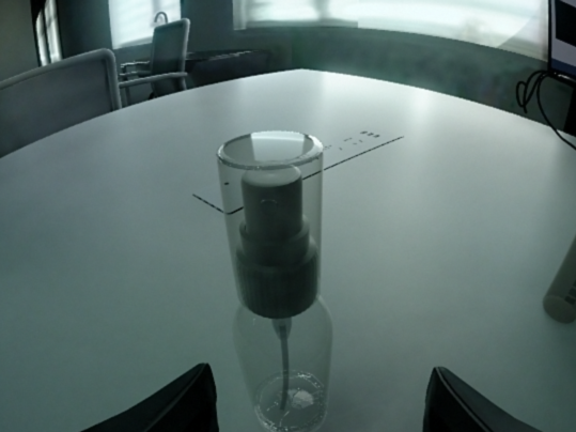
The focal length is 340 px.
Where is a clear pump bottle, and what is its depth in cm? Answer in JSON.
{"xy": [301, 343], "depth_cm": 9.2}
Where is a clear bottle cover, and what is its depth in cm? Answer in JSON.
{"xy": [262, 214], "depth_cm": 6.7}
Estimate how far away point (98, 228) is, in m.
0.258
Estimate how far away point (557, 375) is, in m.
0.153
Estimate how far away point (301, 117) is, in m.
0.518
